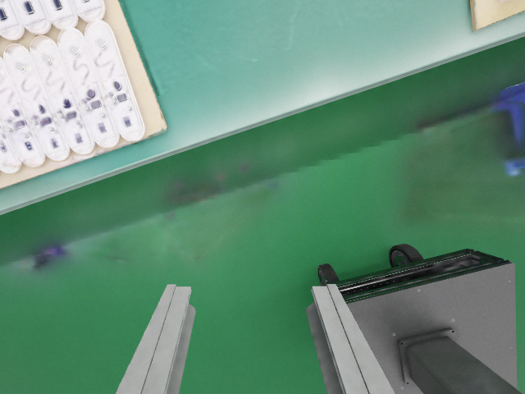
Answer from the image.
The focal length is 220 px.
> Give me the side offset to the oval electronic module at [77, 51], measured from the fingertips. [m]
Left: 0.215 meters
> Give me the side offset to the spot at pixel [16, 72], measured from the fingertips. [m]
Left: 0.298 meters
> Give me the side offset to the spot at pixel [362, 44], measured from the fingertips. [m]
Right: 0.150 meters
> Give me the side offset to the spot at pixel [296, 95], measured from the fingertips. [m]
Right: 0.068 meters
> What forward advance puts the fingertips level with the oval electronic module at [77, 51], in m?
0.276 meters
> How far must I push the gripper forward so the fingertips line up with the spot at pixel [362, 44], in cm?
29.3 centimeters
